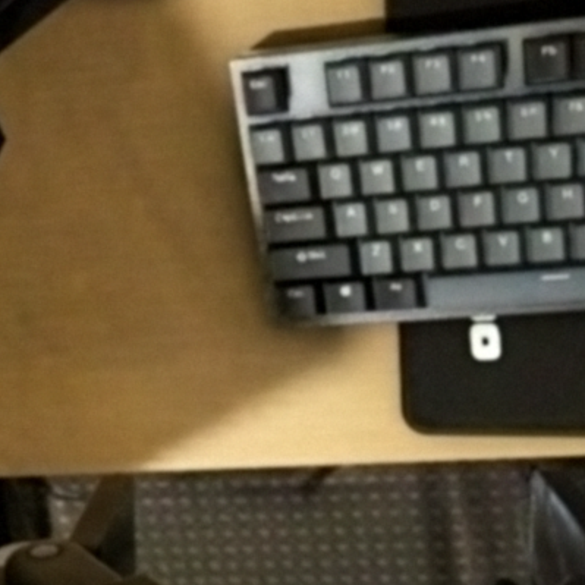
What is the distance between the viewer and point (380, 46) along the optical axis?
0.431 m

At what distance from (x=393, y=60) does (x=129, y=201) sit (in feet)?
0.520

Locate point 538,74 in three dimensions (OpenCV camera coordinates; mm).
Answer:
(103, -91, 413)

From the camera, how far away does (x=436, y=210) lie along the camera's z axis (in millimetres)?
445

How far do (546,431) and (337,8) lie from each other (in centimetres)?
23.0

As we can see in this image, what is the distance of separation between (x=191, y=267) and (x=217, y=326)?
34 millimetres

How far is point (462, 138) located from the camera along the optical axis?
447 mm

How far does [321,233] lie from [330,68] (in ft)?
0.250

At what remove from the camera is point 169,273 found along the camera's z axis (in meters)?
0.510

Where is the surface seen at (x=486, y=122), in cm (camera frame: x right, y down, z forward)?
(8.3, -7.3, 42.4)

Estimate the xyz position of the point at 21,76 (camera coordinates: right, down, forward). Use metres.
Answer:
(-0.136, -0.108, 0.493)

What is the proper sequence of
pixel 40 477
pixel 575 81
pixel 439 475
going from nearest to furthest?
1. pixel 575 81
2. pixel 439 475
3. pixel 40 477

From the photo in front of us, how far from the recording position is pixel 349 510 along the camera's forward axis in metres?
1.399

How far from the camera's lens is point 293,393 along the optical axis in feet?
1.698

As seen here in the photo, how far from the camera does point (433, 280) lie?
0.457 metres

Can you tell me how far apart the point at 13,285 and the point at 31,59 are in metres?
0.120

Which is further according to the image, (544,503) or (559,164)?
(559,164)

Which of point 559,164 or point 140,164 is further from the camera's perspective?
point 140,164

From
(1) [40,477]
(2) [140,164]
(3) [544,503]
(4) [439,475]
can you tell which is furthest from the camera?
(1) [40,477]

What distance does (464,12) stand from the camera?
445mm

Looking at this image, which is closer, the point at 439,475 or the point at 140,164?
the point at 140,164

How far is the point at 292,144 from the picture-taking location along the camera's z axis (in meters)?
0.453

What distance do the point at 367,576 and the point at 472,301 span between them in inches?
41.27
